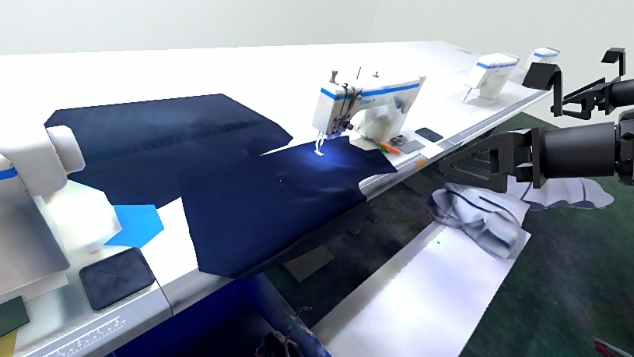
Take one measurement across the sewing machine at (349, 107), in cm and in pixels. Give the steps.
Real span ≈ 25.3 cm
Edge pixels: (347, 73), (352, 144)
Span in pixels = √((352 - 347)² + (144 - 73)²) = 71 px
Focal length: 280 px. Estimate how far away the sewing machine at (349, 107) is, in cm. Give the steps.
Distance = focal length × real span / span in pixels = 280 × 25.3 / 71 = 99.8 cm
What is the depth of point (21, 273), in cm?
45.1
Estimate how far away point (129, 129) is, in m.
0.811
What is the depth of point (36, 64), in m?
1.046
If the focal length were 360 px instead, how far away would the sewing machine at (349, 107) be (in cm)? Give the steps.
Distance = focal length × real span / span in pixels = 360 × 25.3 / 71 = 128.3 cm
